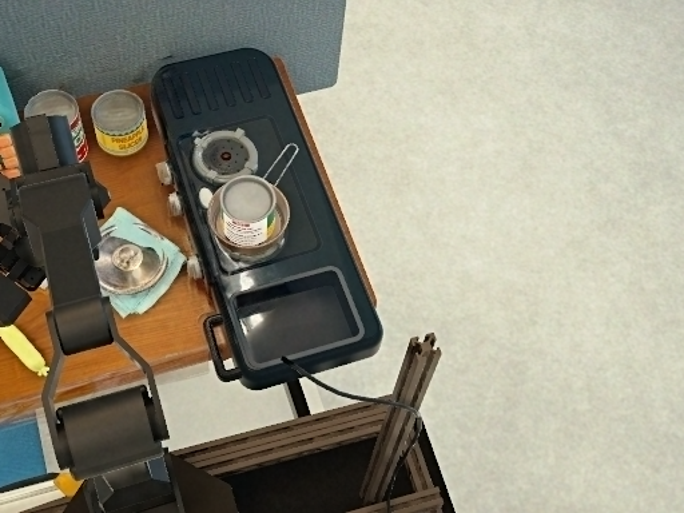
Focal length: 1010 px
Measured from the camera, the yellow-green handled scoop located at [30, 352] is 1.16 m away.
The saucepan located at [279, 209] is at a depth of 1.24 m.
Seen from the camera, the folded light blue cloth located at [124, 219] lies at a depth of 1.26 m.
The range from the camera to pixel [104, 294] is 1.22 m.
The distance between the lens and pixel [281, 32] is 1.41 m.
The distance between the lens and pixel [258, 131] is 1.31 m.
The actual distance between the folded light blue cloth located at [124, 219] and the saucepan located at [279, 209] is close to 0.20 m.
The z-distance from the camera to pixel [144, 342] is 1.20 m.
